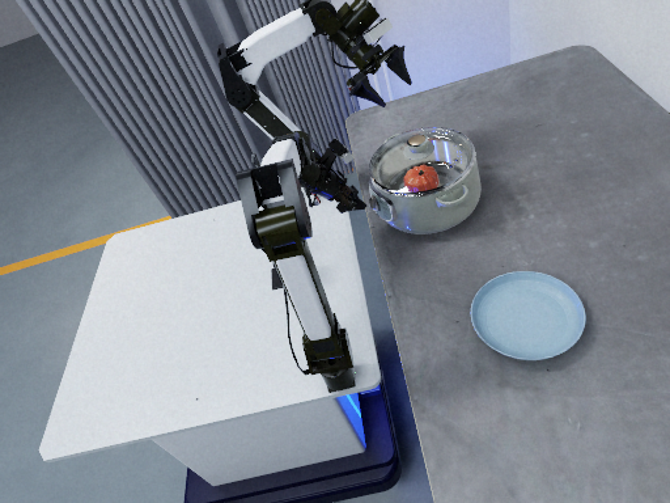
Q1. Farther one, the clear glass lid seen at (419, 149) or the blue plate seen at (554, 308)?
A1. The clear glass lid.

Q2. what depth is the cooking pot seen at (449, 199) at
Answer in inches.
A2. 41.1 inches.

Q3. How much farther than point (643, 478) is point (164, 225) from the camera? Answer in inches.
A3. 28.2 inches.

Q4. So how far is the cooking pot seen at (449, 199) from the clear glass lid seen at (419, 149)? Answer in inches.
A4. 5.0 inches.

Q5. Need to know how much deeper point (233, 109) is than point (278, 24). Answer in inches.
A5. 46.7 inches.

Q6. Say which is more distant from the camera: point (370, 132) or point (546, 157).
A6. Point (370, 132).

